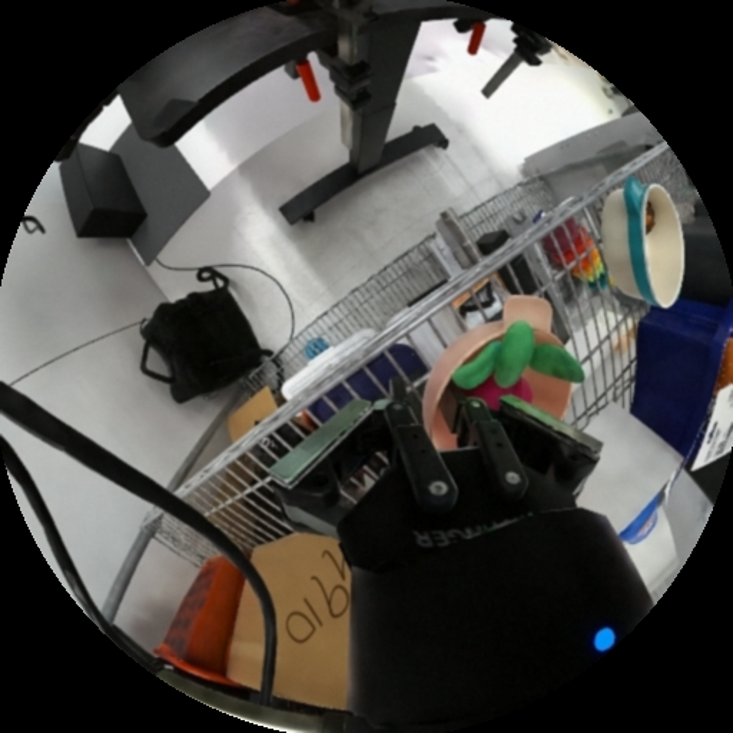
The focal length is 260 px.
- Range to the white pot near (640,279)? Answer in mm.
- 126 millimeters.
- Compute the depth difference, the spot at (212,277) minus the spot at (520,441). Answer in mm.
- 679 millimeters.
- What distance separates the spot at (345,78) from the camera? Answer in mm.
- 113 millimeters.
